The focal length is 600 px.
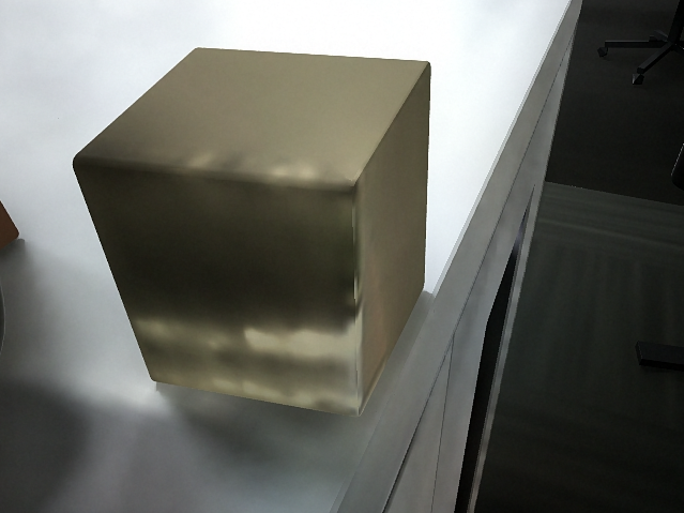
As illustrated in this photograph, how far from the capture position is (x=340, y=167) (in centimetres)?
11.7

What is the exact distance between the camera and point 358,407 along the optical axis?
15.5cm

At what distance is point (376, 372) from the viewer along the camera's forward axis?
0.537ft

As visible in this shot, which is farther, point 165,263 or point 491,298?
point 491,298

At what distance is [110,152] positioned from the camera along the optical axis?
12.4 centimetres

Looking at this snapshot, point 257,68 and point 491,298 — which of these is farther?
point 491,298

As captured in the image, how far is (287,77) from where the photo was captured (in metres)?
0.140

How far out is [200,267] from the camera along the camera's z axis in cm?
13.5

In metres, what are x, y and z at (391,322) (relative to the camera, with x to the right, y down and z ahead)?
(0.014, 0.018, 0.167)

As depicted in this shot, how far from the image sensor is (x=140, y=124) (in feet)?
0.429

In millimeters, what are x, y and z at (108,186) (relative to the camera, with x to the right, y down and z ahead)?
(-49, -15, 126)

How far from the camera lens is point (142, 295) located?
146mm

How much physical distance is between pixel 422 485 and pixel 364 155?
0.206 m

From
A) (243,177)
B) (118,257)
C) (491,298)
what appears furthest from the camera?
(491,298)

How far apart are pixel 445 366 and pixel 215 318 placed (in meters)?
0.139
